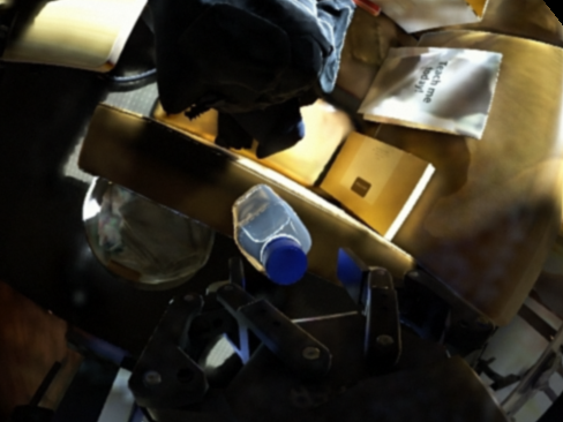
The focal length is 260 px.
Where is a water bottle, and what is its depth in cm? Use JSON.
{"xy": [262, 210], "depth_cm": 22.2}
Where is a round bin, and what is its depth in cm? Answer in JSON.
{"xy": [144, 283], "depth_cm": 78.9}
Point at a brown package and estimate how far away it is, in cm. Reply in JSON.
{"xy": [365, 171], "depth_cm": 49.2}
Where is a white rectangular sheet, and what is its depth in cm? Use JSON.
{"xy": [407, 98], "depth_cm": 41.2}
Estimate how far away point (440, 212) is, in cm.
36.3
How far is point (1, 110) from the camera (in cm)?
76.2
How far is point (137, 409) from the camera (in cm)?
117.1
